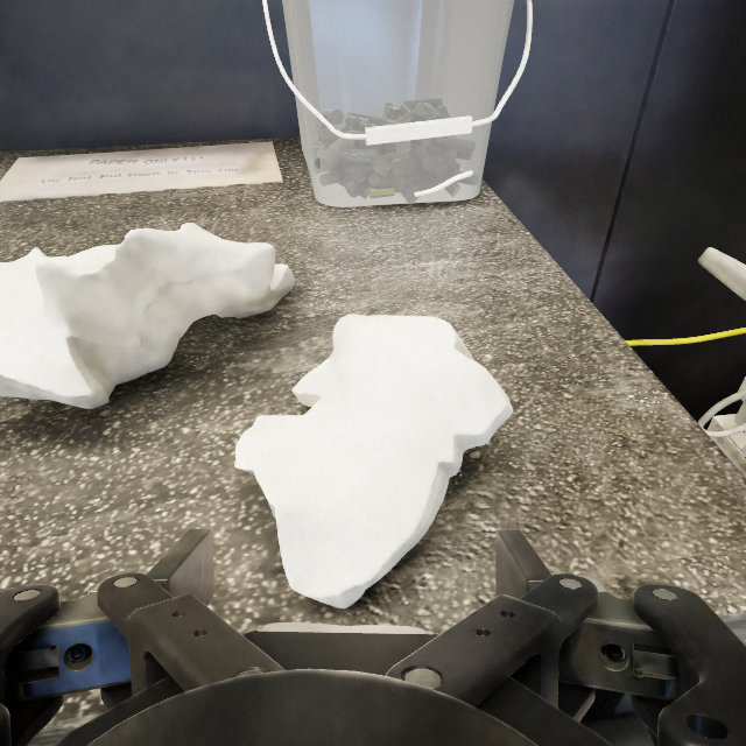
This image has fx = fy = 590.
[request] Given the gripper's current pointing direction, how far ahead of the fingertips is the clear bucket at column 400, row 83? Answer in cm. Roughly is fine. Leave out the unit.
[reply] 29
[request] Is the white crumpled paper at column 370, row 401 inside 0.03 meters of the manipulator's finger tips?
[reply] Nope.
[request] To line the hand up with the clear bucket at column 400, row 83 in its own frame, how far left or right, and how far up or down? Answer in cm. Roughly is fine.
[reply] 3 to the right; 26 up
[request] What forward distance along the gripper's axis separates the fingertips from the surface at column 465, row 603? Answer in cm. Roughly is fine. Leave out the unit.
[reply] 3
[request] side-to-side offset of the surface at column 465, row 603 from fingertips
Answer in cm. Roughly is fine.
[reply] 4 to the right
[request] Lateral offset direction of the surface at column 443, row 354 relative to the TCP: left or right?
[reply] right
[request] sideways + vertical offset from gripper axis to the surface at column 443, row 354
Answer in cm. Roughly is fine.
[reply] 3 to the right; 6 up
